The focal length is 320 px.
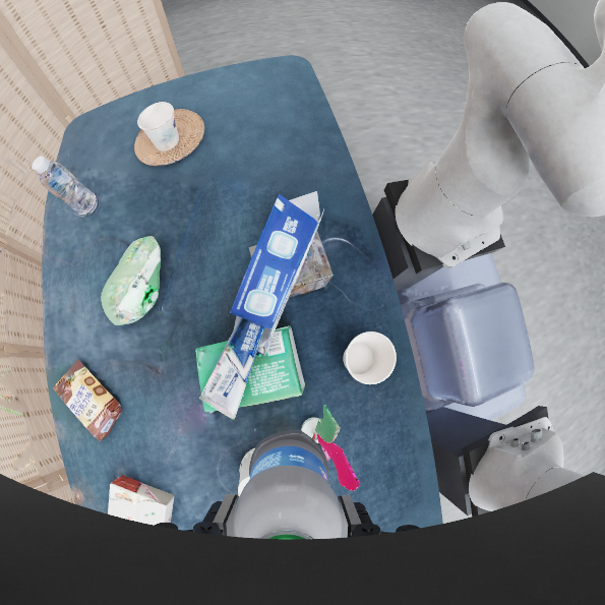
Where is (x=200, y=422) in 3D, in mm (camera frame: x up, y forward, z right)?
(-196, 475, -166)

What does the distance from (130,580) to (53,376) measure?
665 millimetres

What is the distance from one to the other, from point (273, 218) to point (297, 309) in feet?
0.526

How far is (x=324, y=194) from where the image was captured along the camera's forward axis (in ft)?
1.805

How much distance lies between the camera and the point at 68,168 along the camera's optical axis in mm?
546

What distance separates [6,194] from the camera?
0.622 meters

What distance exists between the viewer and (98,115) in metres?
0.573

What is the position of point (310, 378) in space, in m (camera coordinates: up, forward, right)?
(-0.121, 0.495, 0.013)

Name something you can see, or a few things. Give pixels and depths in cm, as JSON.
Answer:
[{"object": "blue toothpaste box", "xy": [269, 274], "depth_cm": 41.2}, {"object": "woven coaster", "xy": [144, 149], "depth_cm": 54.8}, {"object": "green snack packet", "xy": [136, 295], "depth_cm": 46.1}]

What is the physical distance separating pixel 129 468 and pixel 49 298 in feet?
1.206

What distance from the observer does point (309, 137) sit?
571 mm

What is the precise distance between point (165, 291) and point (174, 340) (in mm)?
86

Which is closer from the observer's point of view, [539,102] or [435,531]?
[435,531]

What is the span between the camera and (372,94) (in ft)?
4.857

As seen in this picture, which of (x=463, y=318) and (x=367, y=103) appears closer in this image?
(x=463, y=318)

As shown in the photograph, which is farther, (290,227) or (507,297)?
(507,297)

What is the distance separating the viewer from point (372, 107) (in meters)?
1.461

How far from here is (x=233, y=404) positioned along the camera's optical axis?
1.358 feet
